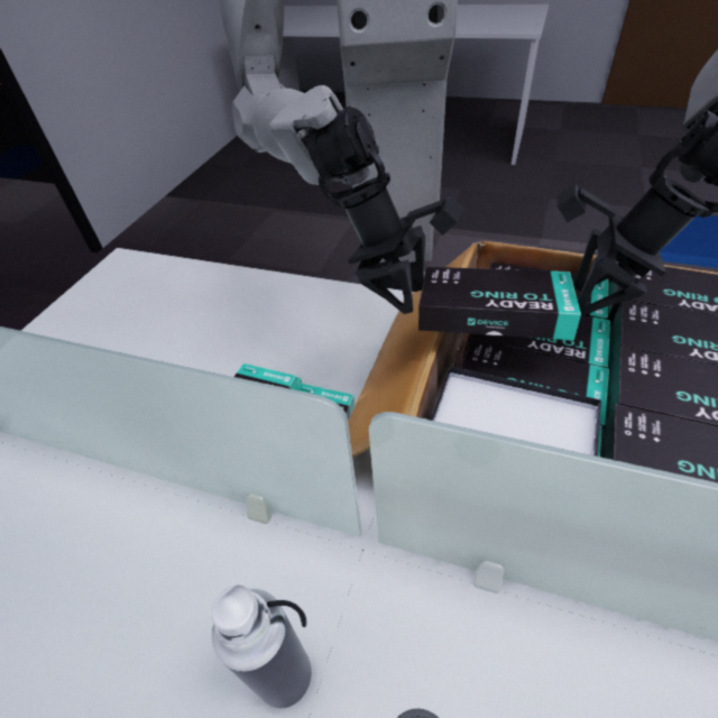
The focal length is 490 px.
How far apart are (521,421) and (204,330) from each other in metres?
0.718

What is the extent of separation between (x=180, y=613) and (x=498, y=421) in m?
0.499

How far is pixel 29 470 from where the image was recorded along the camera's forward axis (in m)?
0.836

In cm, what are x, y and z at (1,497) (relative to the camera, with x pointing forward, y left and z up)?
(80.2, 59.0, -22.9)

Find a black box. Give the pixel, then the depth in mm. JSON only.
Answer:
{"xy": [452, 303], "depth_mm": 628}

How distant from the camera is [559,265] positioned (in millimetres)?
849

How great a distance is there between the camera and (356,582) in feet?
2.206

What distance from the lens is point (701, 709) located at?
552 mm

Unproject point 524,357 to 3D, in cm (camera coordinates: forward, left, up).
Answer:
(71.8, -24.4, 0.2)

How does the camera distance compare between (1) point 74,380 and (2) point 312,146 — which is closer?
(2) point 312,146

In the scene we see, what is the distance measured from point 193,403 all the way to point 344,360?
1.400ft

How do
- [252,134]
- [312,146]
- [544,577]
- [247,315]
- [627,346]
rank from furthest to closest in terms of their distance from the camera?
1. [247,315]
2. [252,134]
3. [627,346]
4. [544,577]
5. [312,146]

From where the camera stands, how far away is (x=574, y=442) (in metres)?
0.586

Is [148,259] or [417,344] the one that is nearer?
[417,344]

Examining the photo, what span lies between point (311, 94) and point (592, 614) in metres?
0.759

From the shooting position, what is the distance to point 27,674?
2.031ft

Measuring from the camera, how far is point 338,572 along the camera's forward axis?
2.242 ft

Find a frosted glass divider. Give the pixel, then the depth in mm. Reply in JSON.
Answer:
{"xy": [671, 555], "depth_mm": 494}

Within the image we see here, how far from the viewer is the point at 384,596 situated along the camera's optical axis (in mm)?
658
